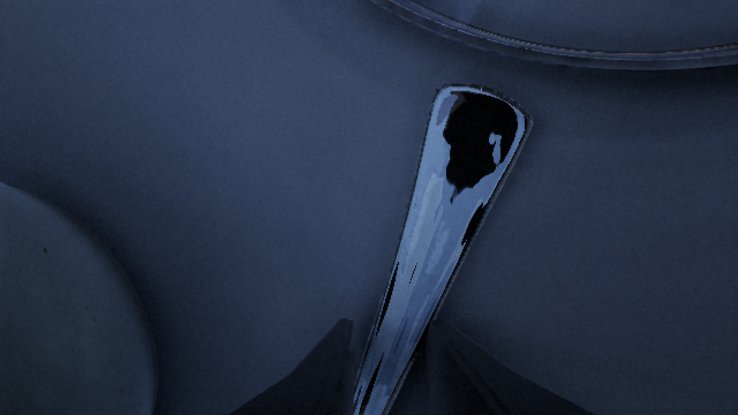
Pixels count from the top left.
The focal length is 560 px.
Is my hand nearer to the spot at pixel (496, 77) or to the spot at pixel (398, 209)? the spot at pixel (398, 209)
Is my hand nearer to the silver spoon or to the spot at pixel (149, 185)? the silver spoon
